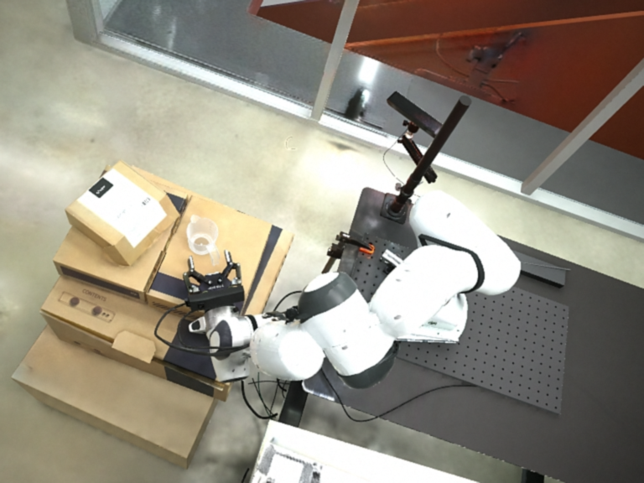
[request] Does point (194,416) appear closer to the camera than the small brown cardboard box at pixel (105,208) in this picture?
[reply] No.
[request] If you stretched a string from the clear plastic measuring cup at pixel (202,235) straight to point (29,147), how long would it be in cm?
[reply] Approximately 125 cm.
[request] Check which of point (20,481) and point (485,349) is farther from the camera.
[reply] Point (20,481).
